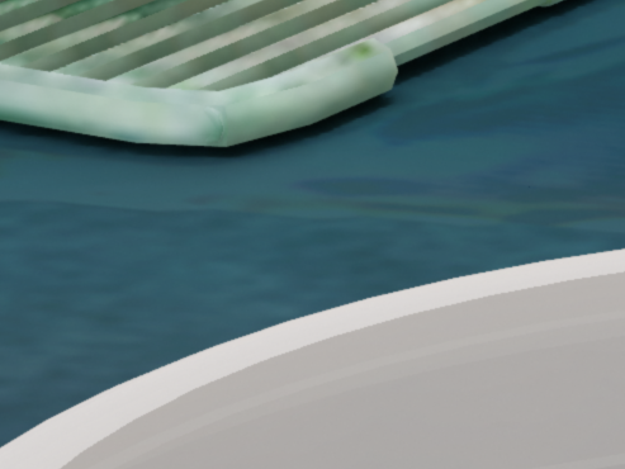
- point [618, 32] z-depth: 55.5 centimeters
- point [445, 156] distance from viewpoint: 52.1 centimeters
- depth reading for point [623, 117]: 53.1 centimeters
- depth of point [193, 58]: 53.6 centimeters
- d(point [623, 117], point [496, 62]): 2.0 centimeters
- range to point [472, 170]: 51.7 centimeters
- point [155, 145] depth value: 52.6 centimeters
